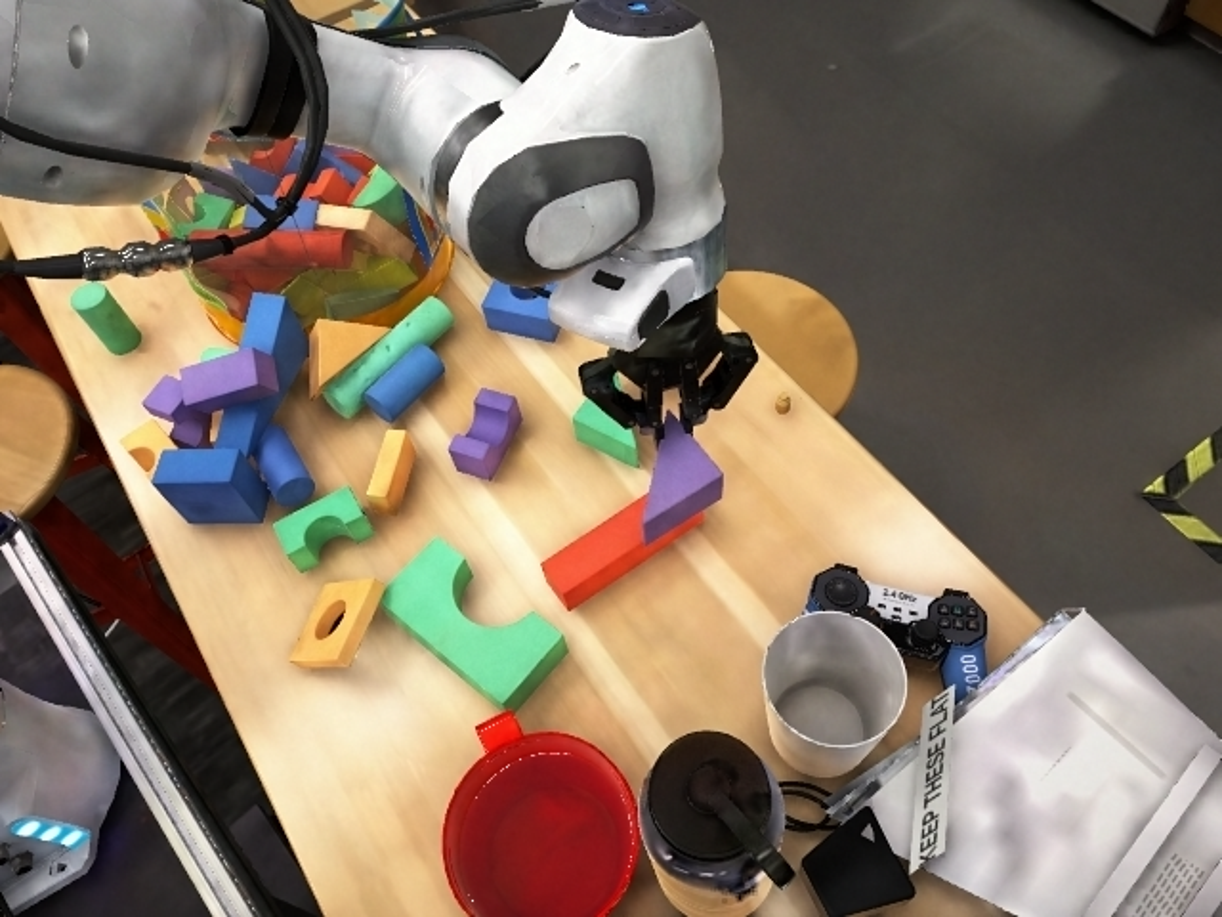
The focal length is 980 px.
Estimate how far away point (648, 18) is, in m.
0.512
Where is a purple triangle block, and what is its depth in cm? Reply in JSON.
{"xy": [680, 497], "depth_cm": 73.8}
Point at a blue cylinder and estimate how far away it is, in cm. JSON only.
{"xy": [390, 405], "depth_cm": 95.4}
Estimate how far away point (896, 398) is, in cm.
217.1
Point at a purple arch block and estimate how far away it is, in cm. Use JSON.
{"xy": [497, 438], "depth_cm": 93.6}
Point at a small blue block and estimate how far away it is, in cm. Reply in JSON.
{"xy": [275, 465], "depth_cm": 91.7}
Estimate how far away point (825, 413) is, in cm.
94.2
